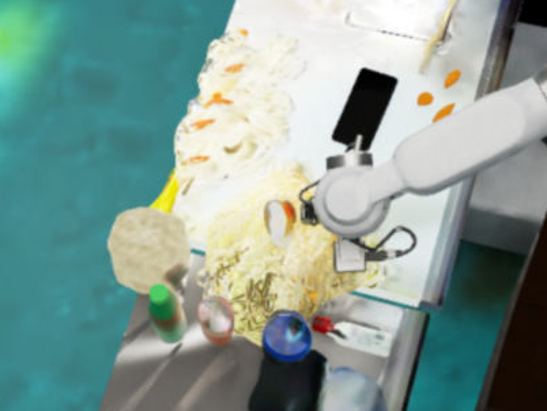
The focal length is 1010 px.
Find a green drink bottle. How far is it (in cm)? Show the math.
Position in the image: (172, 330)
Edge pixels: (149, 318), (182, 308)
Apparent size = √((182 − 149)² + (318 − 308)²) = 34 px
Physical size ≈ 5.5 cm
Depth = focal length × physical size / apparent size = 1010 × 5.5 / 34 = 163.4 cm
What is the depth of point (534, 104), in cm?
116.4
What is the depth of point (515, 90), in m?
1.172
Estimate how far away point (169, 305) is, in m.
1.591
